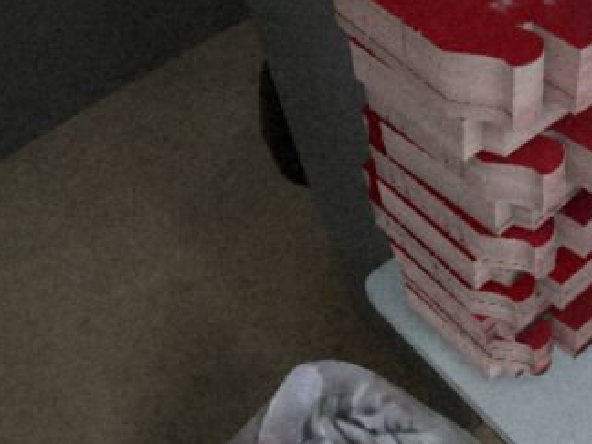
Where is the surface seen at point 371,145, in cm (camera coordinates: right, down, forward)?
(7.2, -7.4, 68.9)

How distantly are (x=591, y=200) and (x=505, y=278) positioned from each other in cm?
11.0

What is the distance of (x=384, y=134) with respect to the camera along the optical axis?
2.139 ft

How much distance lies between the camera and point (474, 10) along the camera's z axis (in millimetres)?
476

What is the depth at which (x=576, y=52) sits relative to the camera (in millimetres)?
430

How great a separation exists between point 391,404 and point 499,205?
0.446 m

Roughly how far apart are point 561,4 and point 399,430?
0.613 meters

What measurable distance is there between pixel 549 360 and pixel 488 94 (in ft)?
1.210

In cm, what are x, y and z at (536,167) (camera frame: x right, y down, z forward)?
(17.4, -4.0, 50.6)

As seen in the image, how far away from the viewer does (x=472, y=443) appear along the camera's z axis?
2.968ft

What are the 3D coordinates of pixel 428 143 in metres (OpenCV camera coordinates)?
(0.109, -0.065, 0.590)

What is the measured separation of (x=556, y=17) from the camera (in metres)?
0.451

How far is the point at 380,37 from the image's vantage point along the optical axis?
537mm

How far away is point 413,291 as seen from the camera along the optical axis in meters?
0.842

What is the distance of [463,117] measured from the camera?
1.618ft

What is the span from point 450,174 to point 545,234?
3.68 inches

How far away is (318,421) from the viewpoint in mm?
918
